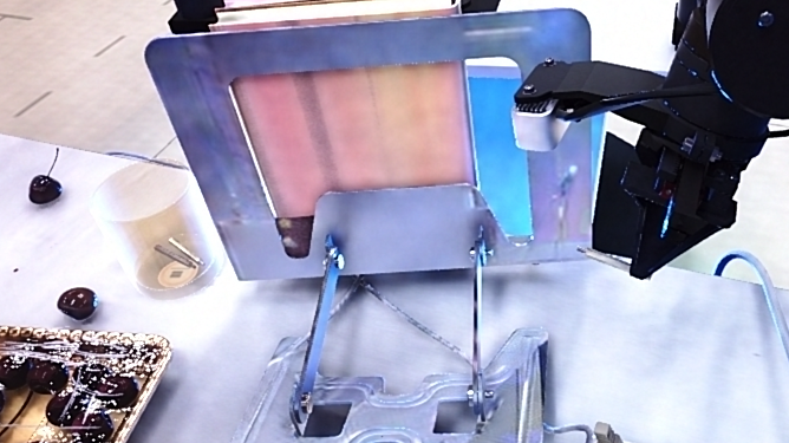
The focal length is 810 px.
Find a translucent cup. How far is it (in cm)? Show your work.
Location: (167, 235)
Endpoints: (130, 164), (183, 297)
Size in pixels = √((183 - 130)² + (297 - 164)²) = 143 px
Actual size ≈ 11.5 cm
Depth = focal length × actual size / size in pixels = 810 × 11.5 / 143 = 65.1 cm
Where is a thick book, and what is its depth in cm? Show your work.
Location: (359, 148)
Endpoints: (251, 148), (472, 125)
Size in pixels = √((472 - 251)² + (148 - 125)²) = 222 px
Actual size ≈ 15.3 cm
Depth = focal length × actual size / size in pixels = 810 × 15.3 / 222 = 55.8 cm
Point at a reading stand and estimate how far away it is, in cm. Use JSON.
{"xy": [513, 382], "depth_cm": 53.9}
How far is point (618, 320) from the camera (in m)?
0.610
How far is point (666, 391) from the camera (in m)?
0.560
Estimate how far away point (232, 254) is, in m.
0.616
